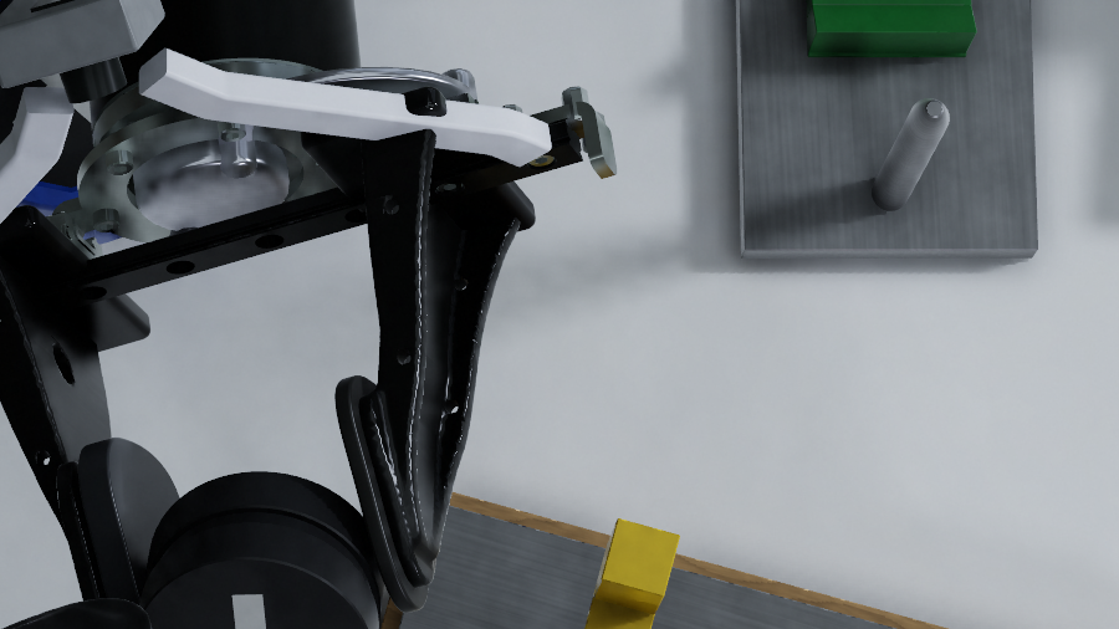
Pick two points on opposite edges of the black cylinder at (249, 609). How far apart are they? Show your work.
Real span: about 4.7 cm
Edge pixels: (140, 597), (378, 625)
Span in pixels = sqrt((378 - 140)^2 + (625 - 597)^2) = 240 px
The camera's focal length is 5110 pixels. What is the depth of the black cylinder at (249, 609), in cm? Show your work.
Depth = focal length * real span / span in pixels = 5110 * 4.7 / 240 = 100.1 cm
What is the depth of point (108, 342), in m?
1.089
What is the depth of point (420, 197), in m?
1.018
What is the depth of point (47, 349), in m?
1.050
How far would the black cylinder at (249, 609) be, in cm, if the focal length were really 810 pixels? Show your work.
Depth = focal length * real span / span in pixels = 810 * 4.7 / 240 = 15.9 cm
